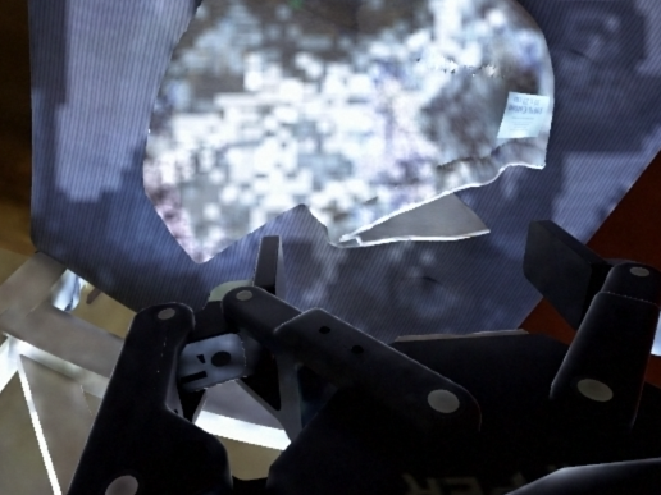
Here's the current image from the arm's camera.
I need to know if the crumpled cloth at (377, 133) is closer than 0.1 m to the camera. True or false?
False

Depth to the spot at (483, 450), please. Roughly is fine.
0.07 m

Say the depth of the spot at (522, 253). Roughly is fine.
0.32 m

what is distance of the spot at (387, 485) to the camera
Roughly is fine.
0.07 m

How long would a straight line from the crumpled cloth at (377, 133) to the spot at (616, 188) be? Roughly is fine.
0.20 m

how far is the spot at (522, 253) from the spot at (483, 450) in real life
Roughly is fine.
0.28 m

